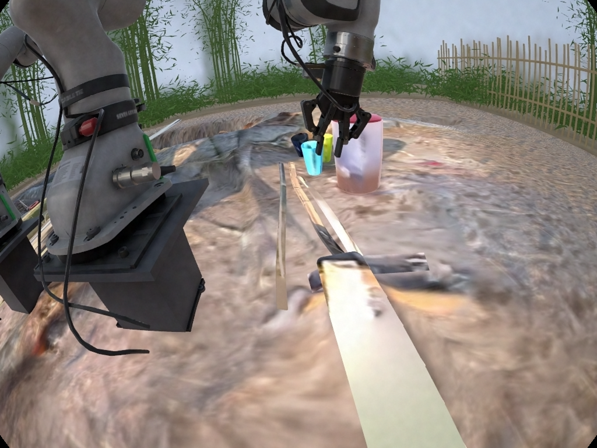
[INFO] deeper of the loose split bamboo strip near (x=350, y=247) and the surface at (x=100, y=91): the loose split bamboo strip near (x=350, y=247)
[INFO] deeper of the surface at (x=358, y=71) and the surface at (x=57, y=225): the surface at (x=358, y=71)
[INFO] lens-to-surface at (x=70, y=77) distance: 18cm
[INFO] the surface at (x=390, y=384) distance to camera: 21cm
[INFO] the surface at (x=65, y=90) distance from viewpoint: 19cm
